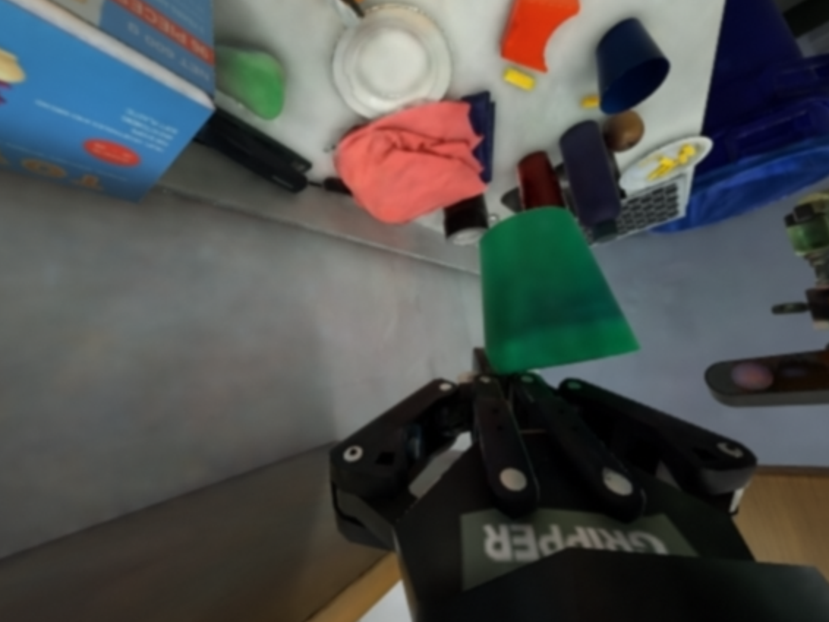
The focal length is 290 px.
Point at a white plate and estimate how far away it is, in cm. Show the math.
Location: (406, 65)
Endpoints: (332, 75), (449, 42)
Apparent span = √((449 - 332)² + (75 - 42)²) = 122 px
Actual span ≈ 14.8 cm
Distance = focal length × actual span / apparent span = 290 × 14.8 / 122 = 35.2 cm
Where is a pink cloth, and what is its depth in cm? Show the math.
Location: (441, 142)
Endpoints: (348, 187), (478, 134)
Apparent span = √((478 - 348)² + (187 - 134)²) = 140 px
Actual span ≈ 23.8 cm
Distance = focal length × actual span / apparent span = 290 × 23.8 / 140 = 49.3 cm
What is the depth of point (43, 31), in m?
0.161
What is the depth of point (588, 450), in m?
0.080
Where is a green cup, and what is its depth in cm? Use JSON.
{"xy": [564, 308], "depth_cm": 12.8}
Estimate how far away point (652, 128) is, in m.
0.580
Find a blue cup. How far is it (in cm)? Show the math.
Location: (624, 87)
Endpoints: (601, 38), (644, 99)
Apparent span = √((644 - 601)² + (99 - 38)²) = 75 px
Actual span ≈ 10.1 cm
Distance = focal length × actual span / apparent span = 290 × 10.1 / 75 = 39.1 cm
